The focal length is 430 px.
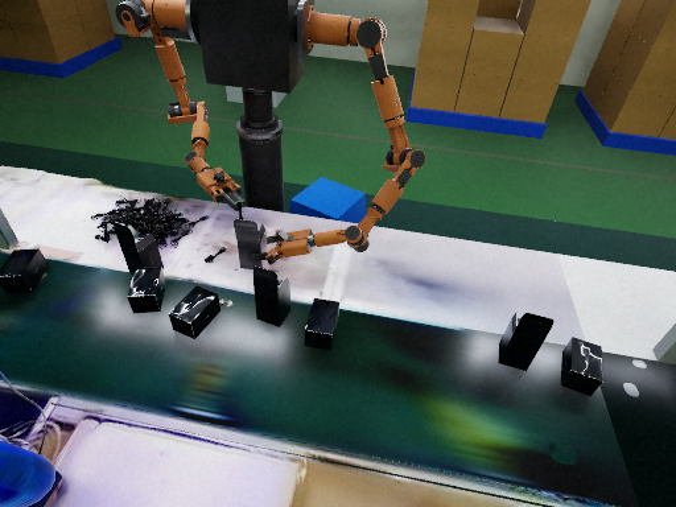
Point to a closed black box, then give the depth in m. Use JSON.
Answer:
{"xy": [190, 322], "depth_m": 1.102}

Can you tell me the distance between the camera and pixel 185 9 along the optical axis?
4.129 feet

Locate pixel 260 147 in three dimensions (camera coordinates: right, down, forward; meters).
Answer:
(-0.271, -0.373, 1.511)

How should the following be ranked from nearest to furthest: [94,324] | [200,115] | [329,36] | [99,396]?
[99,396] < [94,324] < [329,36] < [200,115]

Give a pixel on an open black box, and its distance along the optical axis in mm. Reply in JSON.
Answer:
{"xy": [148, 251], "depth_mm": 1255}

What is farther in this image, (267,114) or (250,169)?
(250,169)

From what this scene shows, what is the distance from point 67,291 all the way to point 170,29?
0.858 meters

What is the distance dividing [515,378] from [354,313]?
45.7 cm

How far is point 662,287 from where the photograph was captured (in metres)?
1.405

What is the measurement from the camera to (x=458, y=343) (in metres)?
1.185

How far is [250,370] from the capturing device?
1.086m

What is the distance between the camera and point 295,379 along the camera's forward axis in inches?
42.23

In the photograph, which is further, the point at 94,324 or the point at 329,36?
the point at 329,36

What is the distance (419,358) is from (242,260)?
607 millimetres

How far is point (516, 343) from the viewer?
3.537 ft

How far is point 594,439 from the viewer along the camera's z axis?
3.274ft

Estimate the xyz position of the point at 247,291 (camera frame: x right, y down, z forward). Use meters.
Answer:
(-0.271, 0.113, 1.292)

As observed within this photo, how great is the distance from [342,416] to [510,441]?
38.6cm

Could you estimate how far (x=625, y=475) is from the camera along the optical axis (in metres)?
0.938
